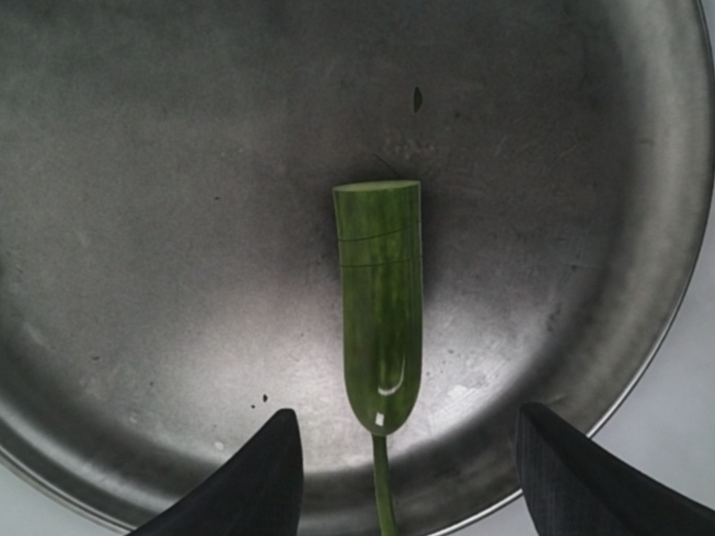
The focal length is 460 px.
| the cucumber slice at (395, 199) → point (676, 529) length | 4 in |
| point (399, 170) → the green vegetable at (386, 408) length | 3 in |
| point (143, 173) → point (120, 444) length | 4 in |
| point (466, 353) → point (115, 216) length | 5 in |
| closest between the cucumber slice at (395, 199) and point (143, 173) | The cucumber slice at (395, 199) |
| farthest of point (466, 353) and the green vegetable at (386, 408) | Point (466, 353) |
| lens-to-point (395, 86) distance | 6 in |
